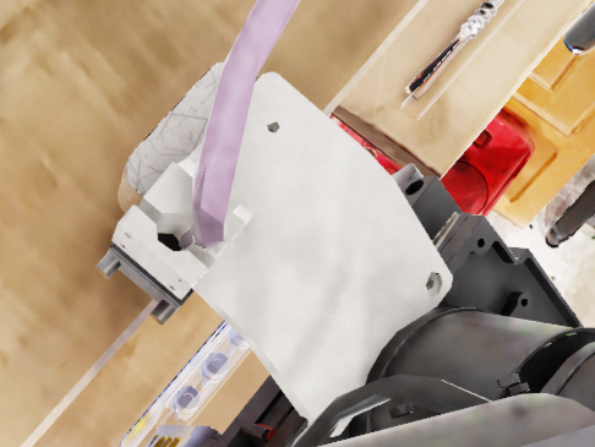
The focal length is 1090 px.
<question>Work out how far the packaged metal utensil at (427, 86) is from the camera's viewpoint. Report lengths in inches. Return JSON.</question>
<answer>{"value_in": 31}</answer>
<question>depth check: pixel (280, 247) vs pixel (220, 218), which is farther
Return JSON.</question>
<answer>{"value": "pixel (280, 247)"}</answer>
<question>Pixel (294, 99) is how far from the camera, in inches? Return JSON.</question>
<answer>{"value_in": 10}</answer>
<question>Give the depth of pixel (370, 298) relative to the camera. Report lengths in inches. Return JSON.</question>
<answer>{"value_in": 10}</answer>
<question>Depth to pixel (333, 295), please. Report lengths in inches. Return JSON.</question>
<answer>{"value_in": 10}</answer>
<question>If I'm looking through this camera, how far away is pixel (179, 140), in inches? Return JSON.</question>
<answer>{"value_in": 10}</answer>
